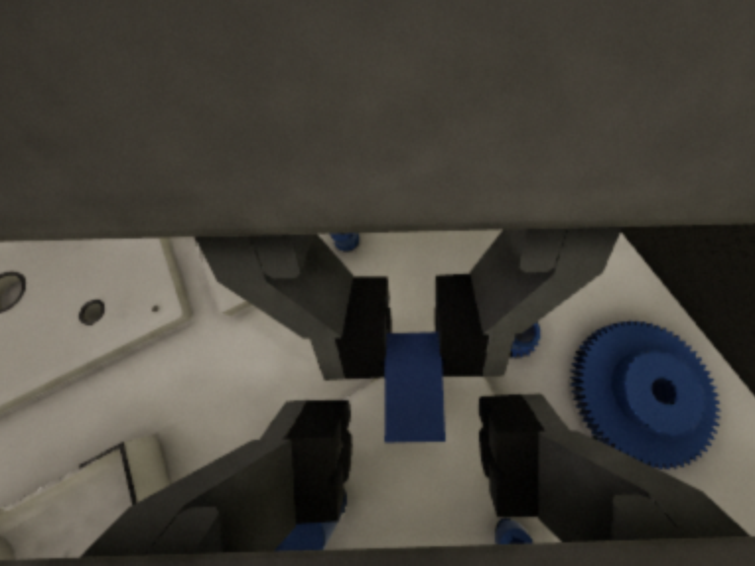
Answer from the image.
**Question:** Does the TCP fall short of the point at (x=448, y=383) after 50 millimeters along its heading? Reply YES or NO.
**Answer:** YES

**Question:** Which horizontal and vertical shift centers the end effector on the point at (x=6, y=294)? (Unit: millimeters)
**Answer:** left 214 millimeters / up 12 millimeters

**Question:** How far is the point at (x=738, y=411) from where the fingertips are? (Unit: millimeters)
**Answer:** 173 millimeters

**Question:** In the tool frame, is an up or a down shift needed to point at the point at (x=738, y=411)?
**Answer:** down

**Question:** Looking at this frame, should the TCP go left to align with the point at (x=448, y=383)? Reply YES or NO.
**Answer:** NO

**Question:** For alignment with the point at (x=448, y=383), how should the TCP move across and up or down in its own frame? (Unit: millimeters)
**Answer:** right 16 millimeters / down 22 millimeters

